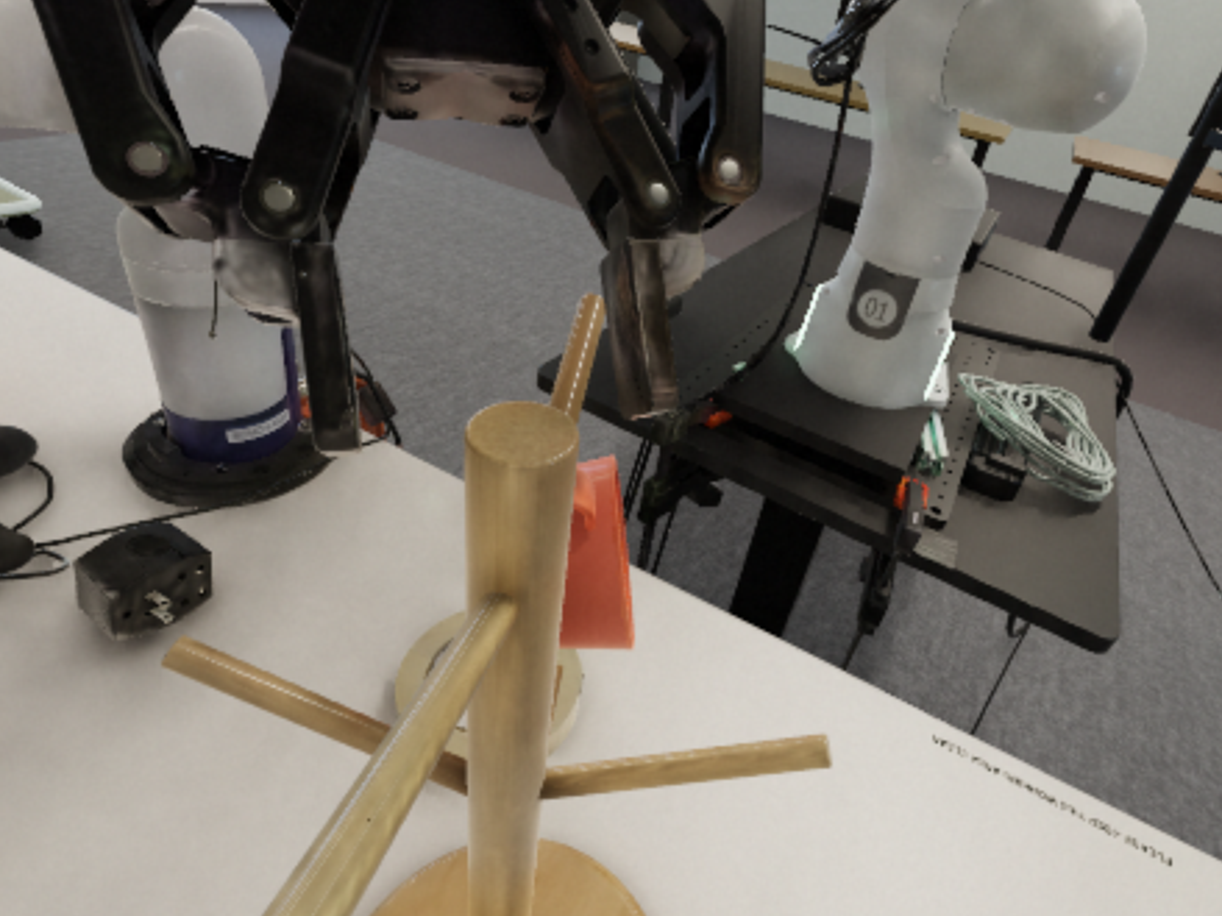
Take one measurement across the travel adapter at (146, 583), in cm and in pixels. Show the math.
Actual span ≈ 6.9 cm
Opposite edges: (125, 531), (164, 628)
Span in the image = √((164 − 125)² + (628 − 531)²) = 105 px
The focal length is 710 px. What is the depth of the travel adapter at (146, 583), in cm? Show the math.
Distance from the camera = focal length × actual span / span in the image = 710 × 6.9 / 105 = 46.7 cm
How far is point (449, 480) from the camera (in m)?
0.643
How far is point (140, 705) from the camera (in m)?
0.431
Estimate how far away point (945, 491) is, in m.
0.694
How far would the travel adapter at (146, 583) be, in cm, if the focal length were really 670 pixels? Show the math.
Distance from the camera = focal length × actual span / span in the image = 670 × 6.9 / 105 = 44.0 cm
